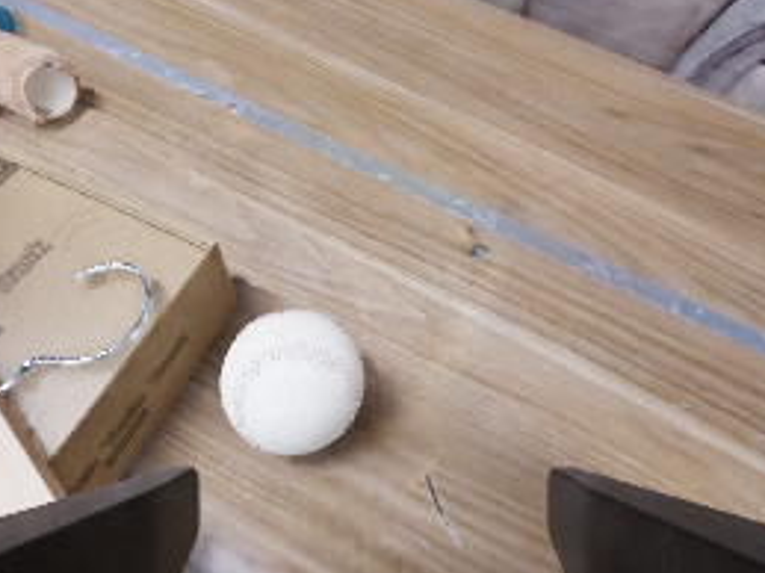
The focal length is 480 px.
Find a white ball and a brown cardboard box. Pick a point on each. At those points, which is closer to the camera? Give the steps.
White ball: at (267, 373), depth: about 21.5 cm
Brown cardboard box: at (33, 237), depth: about 24.1 cm
Depths: 21.5 < 24.1
Closer to the camera: white ball
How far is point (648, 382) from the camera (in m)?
0.31
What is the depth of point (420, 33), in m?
0.46
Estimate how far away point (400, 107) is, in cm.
41.1
